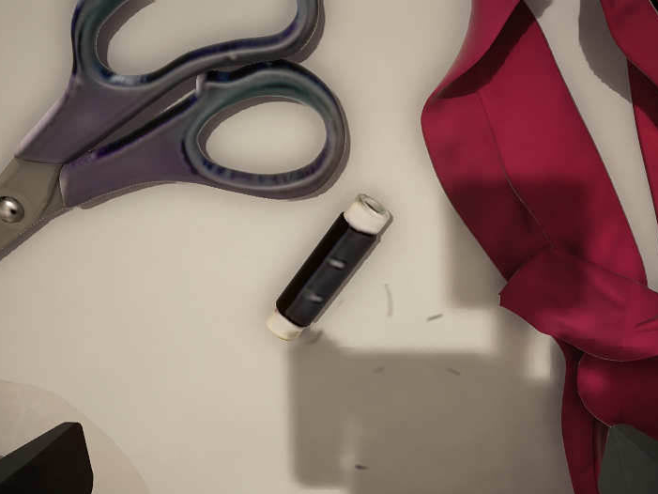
The lateral correction needed for the black thread spool @ (293, 316) is to the left.
The range from the camera to the point at (63, 208) is 23.3 cm.
The Euclidean distance from the gripper fingertips to the point at (654, 127) is 16.7 cm.
The gap between the jaw tips and the point at (463, 100) is about 13.5 cm.
The forward offset of the black thread spool @ (293, 316) from the gripper's fingertips along the tool axis is 11.9 cm.
The side offset from the fingertips to the point at (63, 208) works out to 9.8 cm to the left.
